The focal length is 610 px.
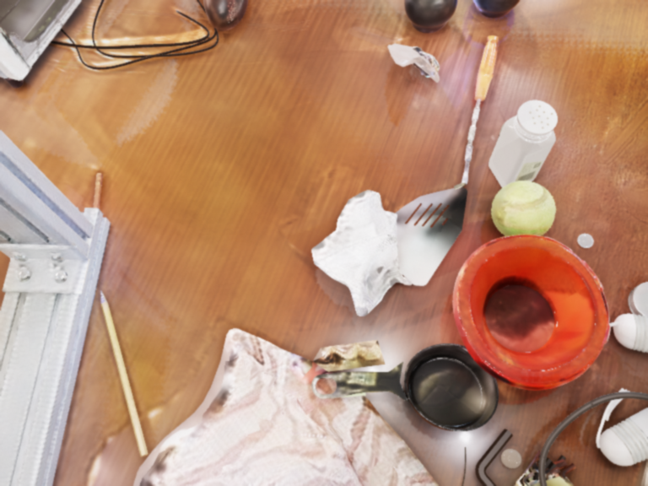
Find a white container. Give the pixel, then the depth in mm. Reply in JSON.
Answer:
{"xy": [515, 151], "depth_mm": 634}

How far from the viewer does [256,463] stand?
561 mm

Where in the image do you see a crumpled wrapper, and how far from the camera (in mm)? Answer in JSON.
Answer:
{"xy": [346, 261], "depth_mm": 629}

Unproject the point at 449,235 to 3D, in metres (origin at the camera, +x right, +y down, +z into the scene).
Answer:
(0.138, -0.008, 0.673)

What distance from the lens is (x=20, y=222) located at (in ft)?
1.84

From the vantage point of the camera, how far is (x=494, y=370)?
1.846 ft

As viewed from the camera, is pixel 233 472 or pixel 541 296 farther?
pixel 541 296

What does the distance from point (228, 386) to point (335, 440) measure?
11.5 centimetres

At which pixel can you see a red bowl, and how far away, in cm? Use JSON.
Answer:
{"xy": [548, 307], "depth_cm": 63.3}

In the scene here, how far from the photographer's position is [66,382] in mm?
617

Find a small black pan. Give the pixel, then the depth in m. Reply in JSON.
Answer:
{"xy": [467, 389], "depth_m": 0.606}

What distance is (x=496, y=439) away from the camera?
58.5 cm

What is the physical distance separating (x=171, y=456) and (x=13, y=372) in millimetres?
182

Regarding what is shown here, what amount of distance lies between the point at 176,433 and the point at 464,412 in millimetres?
278

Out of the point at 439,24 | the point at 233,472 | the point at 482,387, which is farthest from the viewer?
the point at 439,24

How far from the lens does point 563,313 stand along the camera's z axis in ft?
2.04

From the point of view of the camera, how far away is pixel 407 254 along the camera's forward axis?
66.7cm

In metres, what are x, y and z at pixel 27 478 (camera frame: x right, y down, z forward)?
(-0.271, 0.215, 0.560)

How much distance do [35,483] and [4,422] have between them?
0.07m

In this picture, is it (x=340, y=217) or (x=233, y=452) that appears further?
(x=340, y=217)

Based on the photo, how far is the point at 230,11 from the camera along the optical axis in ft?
2.59

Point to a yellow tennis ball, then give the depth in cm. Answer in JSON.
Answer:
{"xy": [515, 213], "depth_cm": 62.2}
